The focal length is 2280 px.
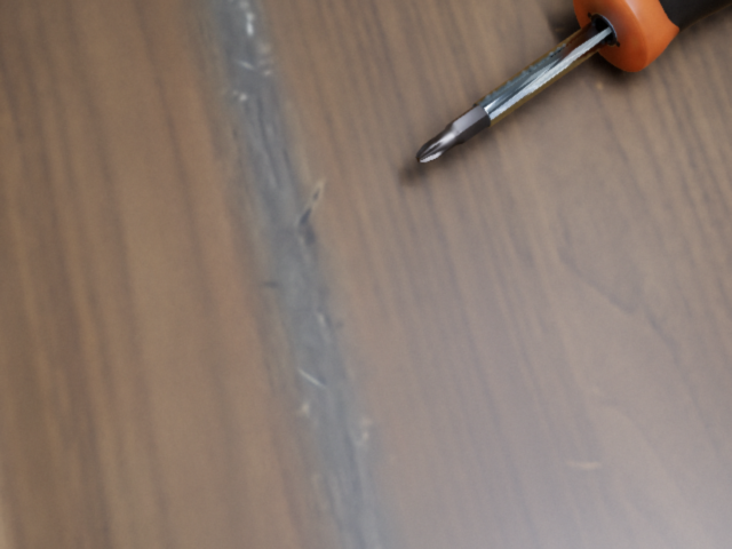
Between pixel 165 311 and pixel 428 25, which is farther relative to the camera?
pixel 428 25

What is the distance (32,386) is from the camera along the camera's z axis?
622 mm

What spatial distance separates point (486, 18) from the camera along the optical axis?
692 mm

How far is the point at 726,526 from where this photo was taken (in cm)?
62.0

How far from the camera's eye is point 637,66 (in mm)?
673

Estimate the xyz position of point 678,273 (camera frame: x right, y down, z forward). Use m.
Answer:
(0.090, 0.000, 0.656)

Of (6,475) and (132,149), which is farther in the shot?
(132,149)

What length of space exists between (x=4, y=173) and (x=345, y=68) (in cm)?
10.6

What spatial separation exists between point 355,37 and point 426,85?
0.087 feet

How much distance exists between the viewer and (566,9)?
27.39 inches

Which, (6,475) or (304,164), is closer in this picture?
(6,475)

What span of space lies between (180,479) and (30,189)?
3.90 inches

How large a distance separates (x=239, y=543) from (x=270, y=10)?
17.1 cm

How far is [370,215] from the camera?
656 millimetres

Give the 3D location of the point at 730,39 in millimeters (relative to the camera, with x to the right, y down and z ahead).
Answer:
(111, -72, 696)

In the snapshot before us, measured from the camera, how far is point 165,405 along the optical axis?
0.623m

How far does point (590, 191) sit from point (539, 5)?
0.217 feet

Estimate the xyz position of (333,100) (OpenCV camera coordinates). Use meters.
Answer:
(-0.010, -0.051, 0.673)

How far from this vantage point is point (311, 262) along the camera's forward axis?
64.7cm

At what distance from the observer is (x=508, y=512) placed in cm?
61.7

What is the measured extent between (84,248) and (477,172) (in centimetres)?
11.6
